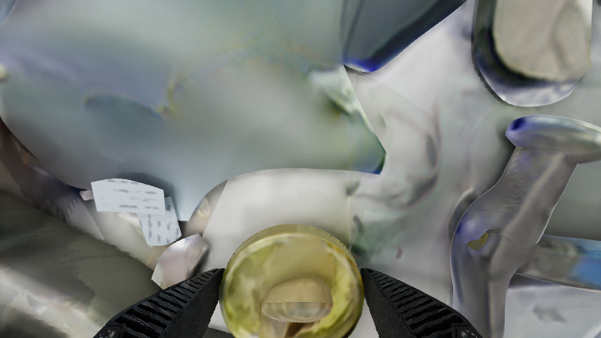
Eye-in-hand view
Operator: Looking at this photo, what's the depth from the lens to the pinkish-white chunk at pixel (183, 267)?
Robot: 13.2 centimeters.
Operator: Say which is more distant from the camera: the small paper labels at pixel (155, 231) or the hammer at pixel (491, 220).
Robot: The small paper labels.
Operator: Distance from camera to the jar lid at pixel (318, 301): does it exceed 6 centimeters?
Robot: Yes.
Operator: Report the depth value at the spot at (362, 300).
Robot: 12.0 centimeters.
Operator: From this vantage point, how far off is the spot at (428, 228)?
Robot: 13.6 centimeters.
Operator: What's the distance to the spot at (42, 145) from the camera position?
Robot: 11.2 centimeters.
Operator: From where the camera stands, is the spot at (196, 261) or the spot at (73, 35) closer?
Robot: The spot at (73, 35).
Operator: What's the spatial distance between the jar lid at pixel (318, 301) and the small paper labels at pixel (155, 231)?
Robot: 11.4 centimeters.
